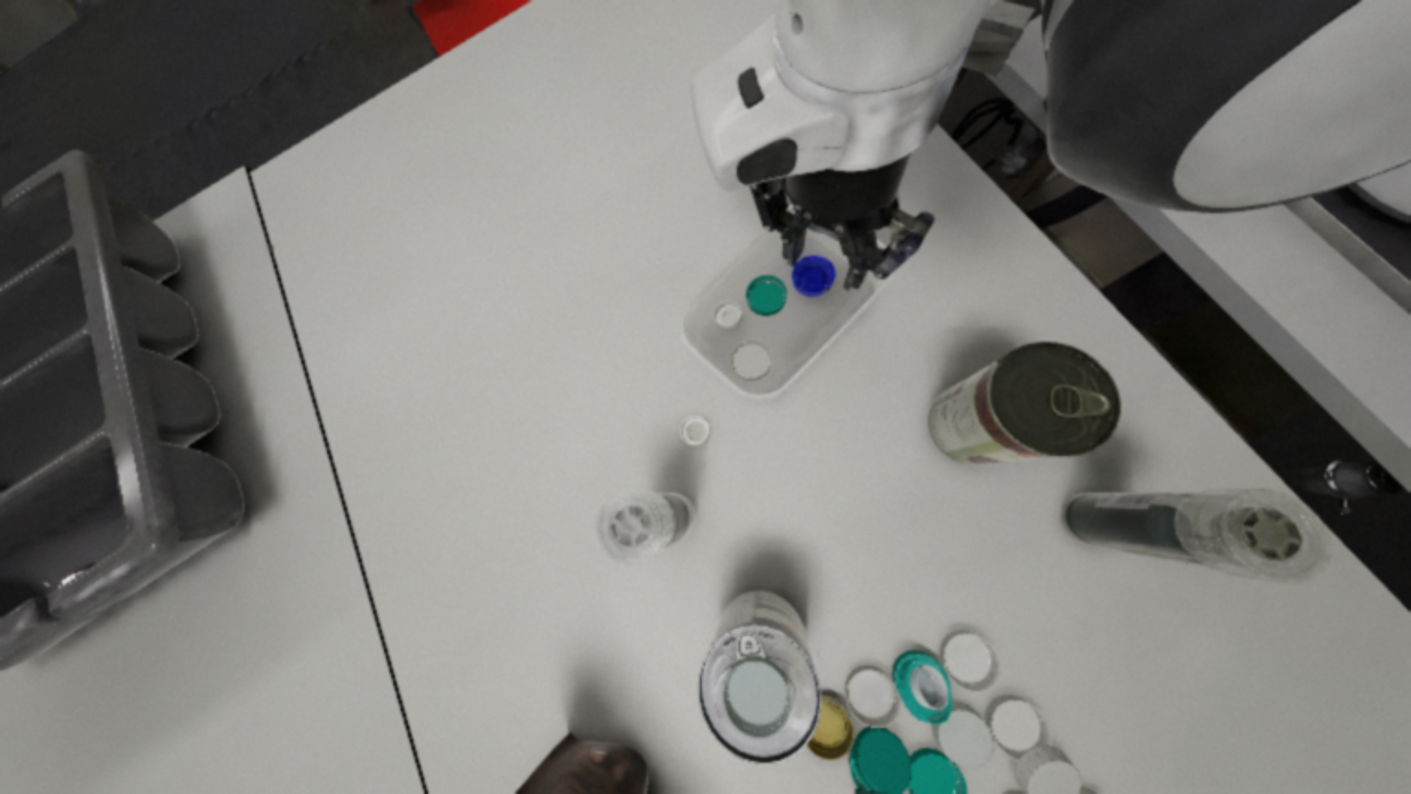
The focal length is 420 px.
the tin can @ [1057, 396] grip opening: 7.5 cm
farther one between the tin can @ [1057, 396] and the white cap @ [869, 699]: the white cap
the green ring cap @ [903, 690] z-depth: 30.9 cm
